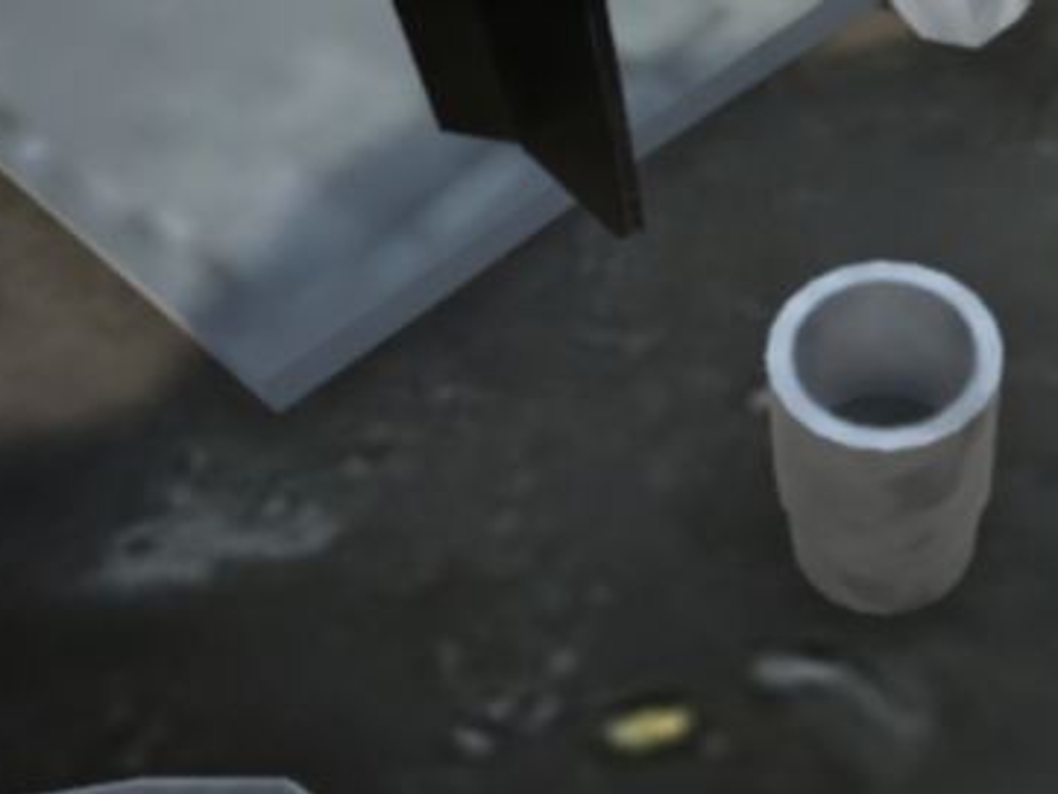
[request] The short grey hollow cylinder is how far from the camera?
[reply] 20.5 centimetres
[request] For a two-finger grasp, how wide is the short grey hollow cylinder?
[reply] 2.6 centimetres
